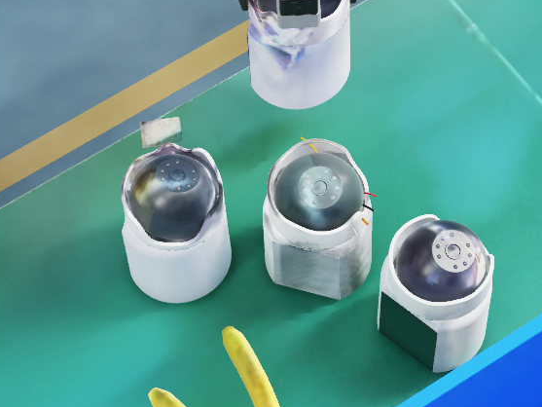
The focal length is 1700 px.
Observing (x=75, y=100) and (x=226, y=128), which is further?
(x=75, y=100)

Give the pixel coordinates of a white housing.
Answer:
[345,254]

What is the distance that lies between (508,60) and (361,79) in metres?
0.138

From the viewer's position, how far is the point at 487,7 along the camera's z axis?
5.304ft

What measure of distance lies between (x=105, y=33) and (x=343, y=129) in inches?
40.76

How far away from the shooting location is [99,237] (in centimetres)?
151.1

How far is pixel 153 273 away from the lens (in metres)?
1.434

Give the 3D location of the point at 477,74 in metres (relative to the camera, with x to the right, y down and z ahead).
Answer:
(0.192, -0.120, 1.581)

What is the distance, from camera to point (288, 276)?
1.461 meters

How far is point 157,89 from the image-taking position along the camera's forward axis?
2.475 m

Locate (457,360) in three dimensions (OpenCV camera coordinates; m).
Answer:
(0.156, 0.132, 1.425)

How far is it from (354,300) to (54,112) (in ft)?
3.553

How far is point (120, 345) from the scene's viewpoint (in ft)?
4.790

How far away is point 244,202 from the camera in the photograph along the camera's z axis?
4.999ft

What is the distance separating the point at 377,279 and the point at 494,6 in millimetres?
312

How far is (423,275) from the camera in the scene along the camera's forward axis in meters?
1.336

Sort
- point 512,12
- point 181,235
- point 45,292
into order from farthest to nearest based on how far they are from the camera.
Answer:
point 512,12 > point 45,292 > point 181,235

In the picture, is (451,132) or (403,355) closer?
(403,355)
